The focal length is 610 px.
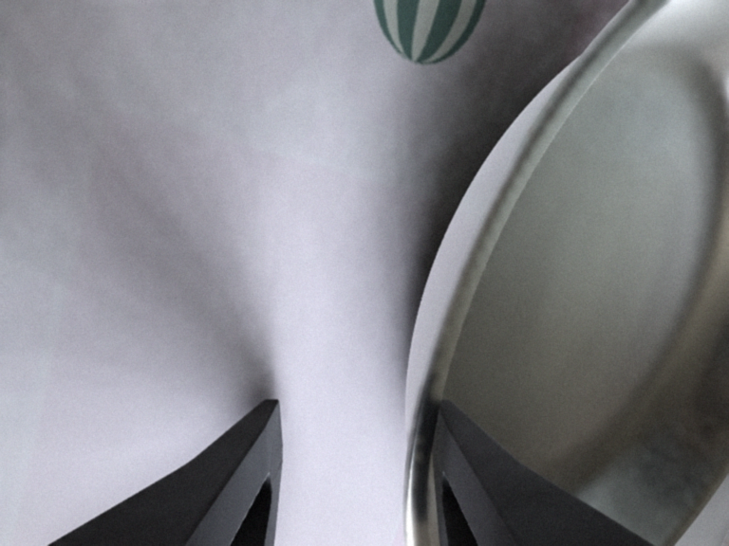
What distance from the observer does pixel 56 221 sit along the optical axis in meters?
0.085

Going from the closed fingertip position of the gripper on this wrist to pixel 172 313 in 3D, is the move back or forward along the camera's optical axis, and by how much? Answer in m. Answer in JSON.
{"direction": "back", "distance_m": 0.020}

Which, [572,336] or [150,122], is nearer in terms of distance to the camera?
[150,122]

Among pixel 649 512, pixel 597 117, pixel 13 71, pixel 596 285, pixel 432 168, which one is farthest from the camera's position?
pixel 649 512

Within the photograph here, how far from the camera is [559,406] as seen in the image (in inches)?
7.59

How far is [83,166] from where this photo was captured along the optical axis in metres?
0.085

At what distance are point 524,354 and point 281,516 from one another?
7.9cm

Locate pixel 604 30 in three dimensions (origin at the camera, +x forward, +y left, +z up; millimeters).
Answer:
(97, -38, 38)

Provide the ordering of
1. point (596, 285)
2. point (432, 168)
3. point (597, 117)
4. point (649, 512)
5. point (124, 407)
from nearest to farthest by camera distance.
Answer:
point (124, 407), point (432, 168), point (597, 117), point (596, 285), point (649, 512)

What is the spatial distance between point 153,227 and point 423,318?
0.054 metres

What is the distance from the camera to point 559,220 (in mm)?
159

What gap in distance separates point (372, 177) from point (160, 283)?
0.045 metres

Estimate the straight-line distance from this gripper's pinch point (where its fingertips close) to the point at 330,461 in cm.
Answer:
2.2

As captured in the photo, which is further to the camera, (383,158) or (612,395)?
(612,395)

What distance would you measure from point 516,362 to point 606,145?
0.063 m

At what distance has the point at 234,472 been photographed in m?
0.082

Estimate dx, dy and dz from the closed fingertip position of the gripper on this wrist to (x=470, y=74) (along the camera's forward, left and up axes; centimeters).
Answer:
(0.5, -2.3, 7.1)

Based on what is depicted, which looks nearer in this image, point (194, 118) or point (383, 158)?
point (194, 118)

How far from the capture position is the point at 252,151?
0.328 ft

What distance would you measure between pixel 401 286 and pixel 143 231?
5.9 cm

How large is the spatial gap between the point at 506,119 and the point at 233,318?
0.075 m

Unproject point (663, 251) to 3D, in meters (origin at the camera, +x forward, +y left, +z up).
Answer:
(0.200, -0.098, 0.007)

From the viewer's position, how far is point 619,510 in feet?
0.681

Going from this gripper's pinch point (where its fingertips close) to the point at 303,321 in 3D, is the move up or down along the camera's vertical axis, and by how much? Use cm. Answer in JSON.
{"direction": "up", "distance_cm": 2.1}

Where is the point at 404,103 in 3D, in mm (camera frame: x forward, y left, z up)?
(117, -8, 33)

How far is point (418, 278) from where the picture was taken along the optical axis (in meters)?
0.136

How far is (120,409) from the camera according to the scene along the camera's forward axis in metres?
0.101
